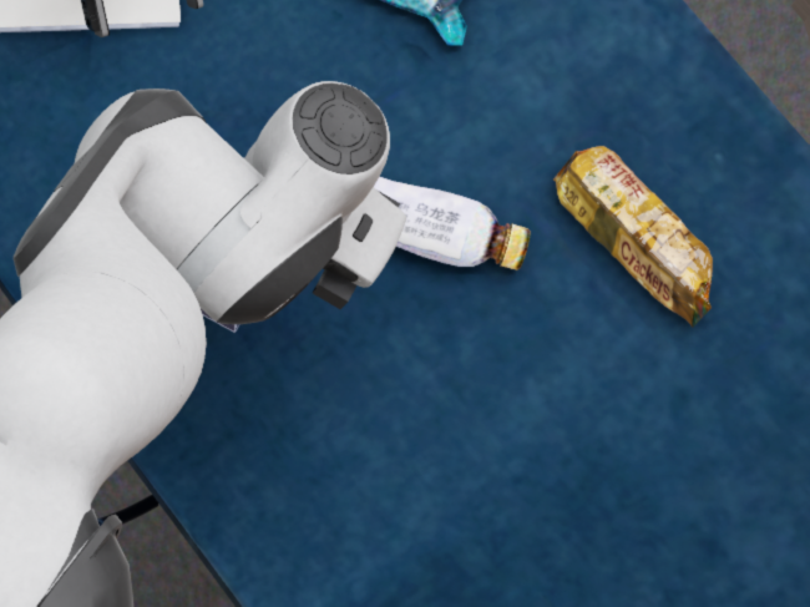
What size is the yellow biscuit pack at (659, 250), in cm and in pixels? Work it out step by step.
Actual size: about 18.2 cm
Opposite edges: (569, 159), (710, 303)
Size in the image = sqrt((710 - 569)^2 + (303 - 159)^2) = 202 px
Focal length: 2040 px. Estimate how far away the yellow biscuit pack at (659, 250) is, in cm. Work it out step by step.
Distance from the camera = focal length * actual size / size in the image = 2040 * 18.2 / 202 = 183.8 cm
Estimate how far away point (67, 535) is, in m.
1.057
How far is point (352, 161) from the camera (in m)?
1.372
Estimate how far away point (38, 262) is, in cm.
121.8
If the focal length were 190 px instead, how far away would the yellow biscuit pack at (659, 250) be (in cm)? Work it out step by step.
Distance from the camera = focal length * actual size / size in the image = 190 * 18.2 / 202 = 17.1 cm
